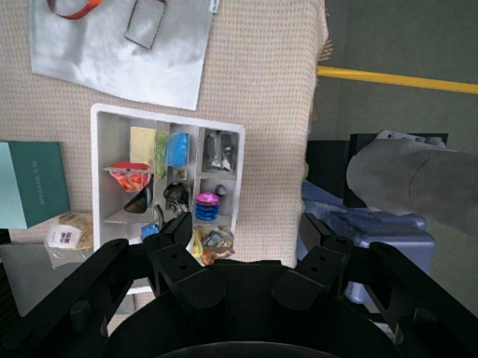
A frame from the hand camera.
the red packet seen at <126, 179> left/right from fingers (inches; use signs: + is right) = -5.1
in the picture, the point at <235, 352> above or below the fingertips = below
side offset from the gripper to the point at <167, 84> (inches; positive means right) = -6.4
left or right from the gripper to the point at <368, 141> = right
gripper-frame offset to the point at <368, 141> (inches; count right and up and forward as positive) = [10.6, 2.4, 11.1]
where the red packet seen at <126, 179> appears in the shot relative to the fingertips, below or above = above
